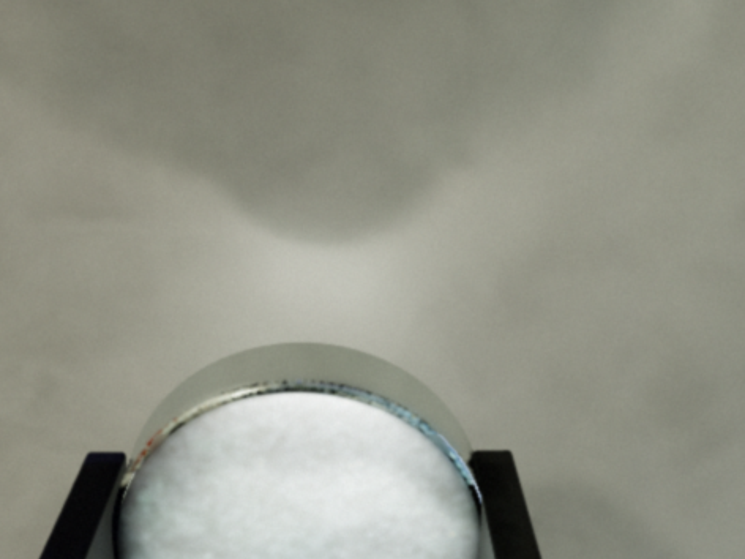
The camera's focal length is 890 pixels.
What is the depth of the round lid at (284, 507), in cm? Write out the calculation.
Real size ≈ 6.0 cm
Endpoints: (113, 507), (481, 507)
Apparent size = 481 - 113 = 368 px
Depth = focal length · real size / apparent size = 890 · 6.0 / 368 = 14.5 cm
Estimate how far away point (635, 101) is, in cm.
23.9
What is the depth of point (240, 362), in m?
0.148
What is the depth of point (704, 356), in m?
0.261
